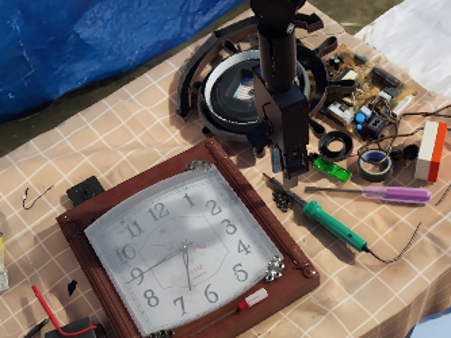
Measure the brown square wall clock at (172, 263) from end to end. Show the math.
True size ≈ 29.5 cm
Endpoints: (100, 302), (271, 210)
Size in the image = sqrt((271 - 100)^2 + (302 - 210)^2) = 194 px
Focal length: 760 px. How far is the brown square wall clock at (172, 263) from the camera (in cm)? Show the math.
Distance = focal length * true size / size in the image = 760 * 29.5 / 194 = 115.6 cm
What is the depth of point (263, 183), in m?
1.27
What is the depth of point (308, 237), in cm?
119.7
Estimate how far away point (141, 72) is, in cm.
224.8
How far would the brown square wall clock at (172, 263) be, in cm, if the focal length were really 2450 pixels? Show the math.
Distance = focal length * true size / size in the image = 2450 * 29.5 / 194 = 372.6 cm
